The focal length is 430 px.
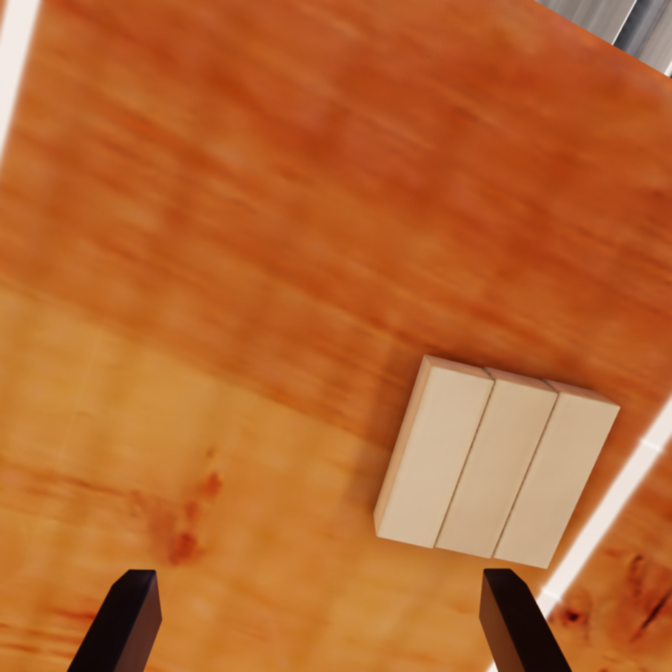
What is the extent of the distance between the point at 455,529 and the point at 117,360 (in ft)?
0.494

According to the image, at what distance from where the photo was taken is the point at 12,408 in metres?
0.175

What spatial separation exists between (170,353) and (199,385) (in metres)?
0.017

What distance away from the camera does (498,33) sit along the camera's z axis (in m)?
0.141

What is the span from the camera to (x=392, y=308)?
0.164m

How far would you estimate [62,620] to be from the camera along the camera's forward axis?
0.202 m

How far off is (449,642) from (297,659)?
74 mm

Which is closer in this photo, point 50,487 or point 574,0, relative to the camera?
point 574,0

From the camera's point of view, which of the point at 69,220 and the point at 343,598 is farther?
the point at 343,598

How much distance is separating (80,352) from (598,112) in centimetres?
20.8

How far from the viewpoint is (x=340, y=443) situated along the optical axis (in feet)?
0.586

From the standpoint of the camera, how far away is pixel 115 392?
17.3 centimetres

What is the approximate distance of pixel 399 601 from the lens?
199 mm

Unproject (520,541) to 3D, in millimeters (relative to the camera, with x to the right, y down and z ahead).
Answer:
(74, 83, 173)

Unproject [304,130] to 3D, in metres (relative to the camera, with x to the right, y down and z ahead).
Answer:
(-0.011, -0.071, 0.148)

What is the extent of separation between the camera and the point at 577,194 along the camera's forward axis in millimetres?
153

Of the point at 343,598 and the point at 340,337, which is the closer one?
the point at 340,337

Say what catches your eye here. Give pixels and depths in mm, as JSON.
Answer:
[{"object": "block", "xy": [438, 436], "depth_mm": 161}]
